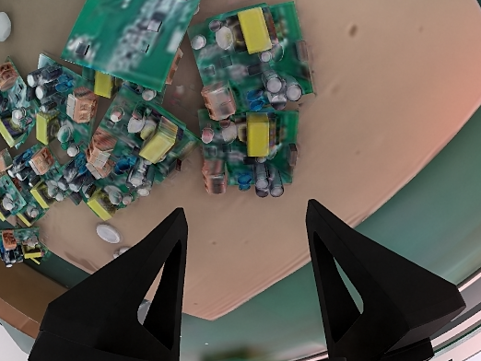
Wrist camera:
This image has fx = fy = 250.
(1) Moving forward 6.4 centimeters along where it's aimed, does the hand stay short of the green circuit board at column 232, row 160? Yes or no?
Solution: no
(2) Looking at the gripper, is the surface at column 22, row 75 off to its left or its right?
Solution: left
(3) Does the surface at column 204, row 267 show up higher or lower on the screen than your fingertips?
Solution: lower
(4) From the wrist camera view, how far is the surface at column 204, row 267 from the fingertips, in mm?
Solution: 107 millimeters
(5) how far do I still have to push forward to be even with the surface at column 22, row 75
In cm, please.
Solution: 3.3 centimeters
